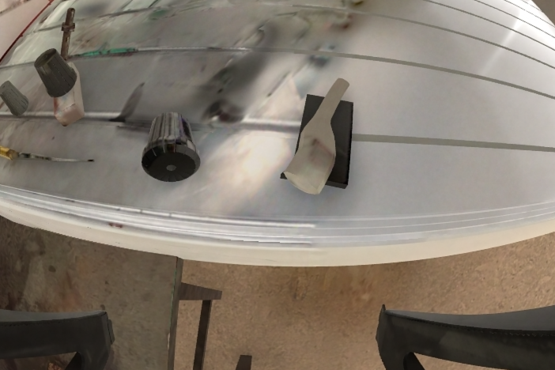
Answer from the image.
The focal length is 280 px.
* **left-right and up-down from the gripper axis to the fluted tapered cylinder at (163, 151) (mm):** 68 to the left and 68 up
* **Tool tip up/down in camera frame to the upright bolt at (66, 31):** up
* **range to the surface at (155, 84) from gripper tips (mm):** 303
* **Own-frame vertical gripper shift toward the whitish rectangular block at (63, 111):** up
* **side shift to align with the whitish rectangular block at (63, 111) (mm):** 220 to the left
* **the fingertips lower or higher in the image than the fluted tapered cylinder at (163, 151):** lower
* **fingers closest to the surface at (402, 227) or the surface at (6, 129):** surface at (402, 227)
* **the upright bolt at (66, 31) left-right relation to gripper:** left
